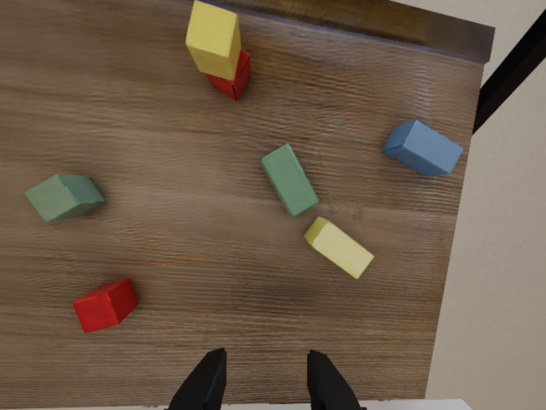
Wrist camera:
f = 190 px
Q1. i need the depth for the long green block at pixel column 293, row 197
Give it in mm. Just the number.
A1. 172

Q2. Is the fingertip distance to the green block at pixel column 51, row 201 shorter than 90 millimetres? (Y/N)
A2. N

Q3. Is the long yellow block at pixel column 356, row 263 sitting left or right of the fingertips?
A3. right

